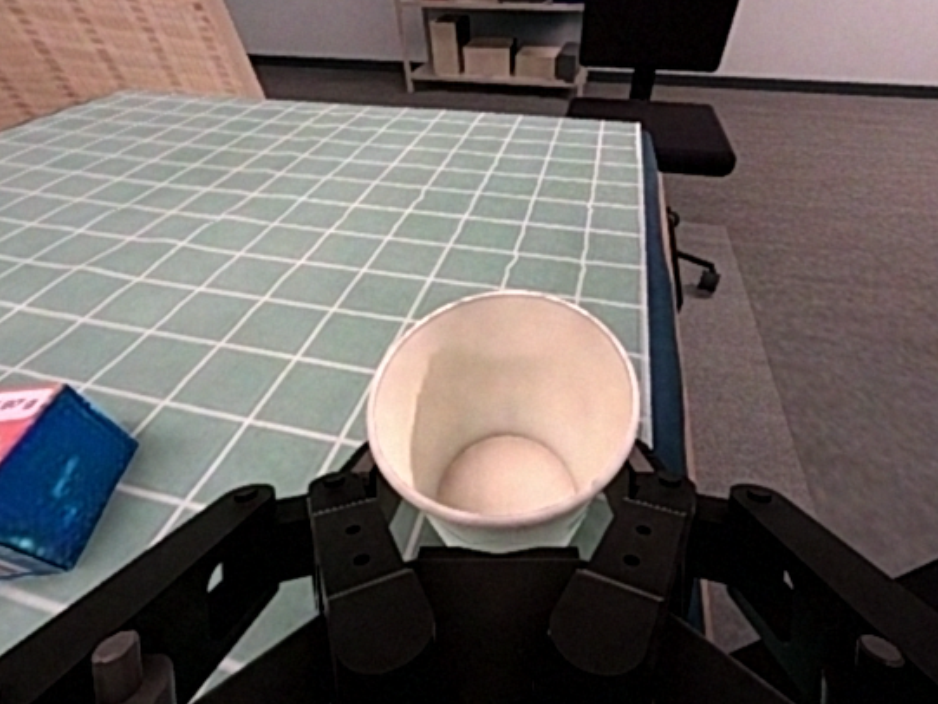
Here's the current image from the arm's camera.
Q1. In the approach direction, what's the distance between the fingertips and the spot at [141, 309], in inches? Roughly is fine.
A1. Roughly 4 inches ahead of the tips.

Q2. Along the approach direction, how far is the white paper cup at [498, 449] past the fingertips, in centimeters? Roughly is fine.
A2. About 3 centimeters, forward only.

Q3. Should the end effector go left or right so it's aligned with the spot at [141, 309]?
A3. Hmm, left.

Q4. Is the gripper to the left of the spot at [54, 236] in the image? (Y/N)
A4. N

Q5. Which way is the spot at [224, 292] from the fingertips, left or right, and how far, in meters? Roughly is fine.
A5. Estimate: 0.18 meters to the left.

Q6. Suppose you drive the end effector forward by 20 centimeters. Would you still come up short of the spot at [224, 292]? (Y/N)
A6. N

